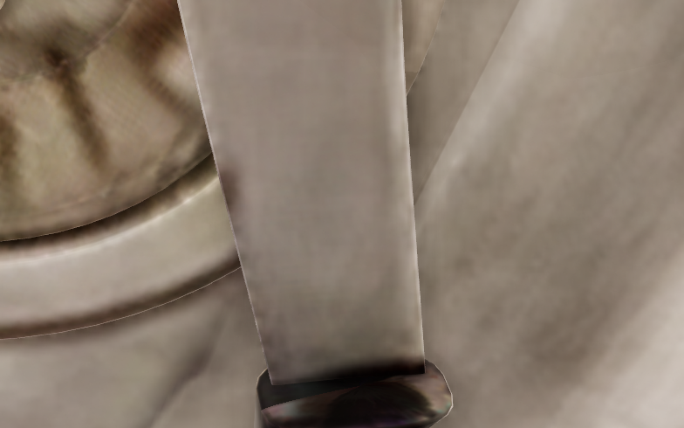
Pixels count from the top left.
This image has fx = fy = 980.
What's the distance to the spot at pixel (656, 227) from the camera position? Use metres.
0.118 m
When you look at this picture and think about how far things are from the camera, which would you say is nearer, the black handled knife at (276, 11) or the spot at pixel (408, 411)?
the black handled knife at (276, 11)
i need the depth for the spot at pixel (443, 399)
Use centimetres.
10.1 cm
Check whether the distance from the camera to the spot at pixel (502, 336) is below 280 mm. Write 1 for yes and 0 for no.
1
